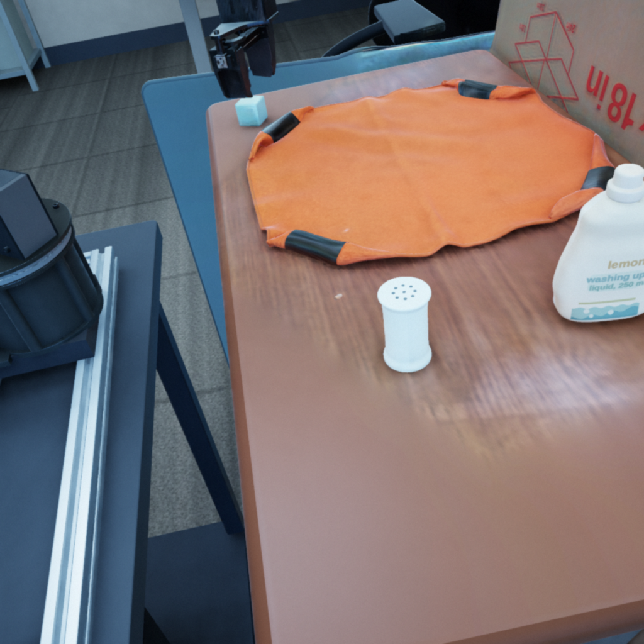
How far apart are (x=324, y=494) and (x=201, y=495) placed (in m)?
0.986

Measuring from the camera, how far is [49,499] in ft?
1.315

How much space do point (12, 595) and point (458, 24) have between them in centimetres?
120.3

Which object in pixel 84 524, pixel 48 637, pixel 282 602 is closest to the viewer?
pixel 282 602

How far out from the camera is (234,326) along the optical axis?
41.8 cm

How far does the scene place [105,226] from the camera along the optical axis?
210.7 centimetres

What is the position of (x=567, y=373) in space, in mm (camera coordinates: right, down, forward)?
(138, 29, 347)

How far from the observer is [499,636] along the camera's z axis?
9.80 inches

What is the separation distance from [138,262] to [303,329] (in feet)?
0.868

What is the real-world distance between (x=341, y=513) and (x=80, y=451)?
0.203 meters

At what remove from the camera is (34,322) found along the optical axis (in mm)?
438

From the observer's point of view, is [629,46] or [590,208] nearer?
[590,208]

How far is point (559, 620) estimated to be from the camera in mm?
250

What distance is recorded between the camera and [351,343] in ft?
1.275

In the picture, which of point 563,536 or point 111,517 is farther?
point 111,517

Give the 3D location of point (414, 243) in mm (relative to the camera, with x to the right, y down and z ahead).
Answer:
(68, -58, 456)

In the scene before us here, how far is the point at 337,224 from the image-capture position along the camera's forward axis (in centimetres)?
48.9
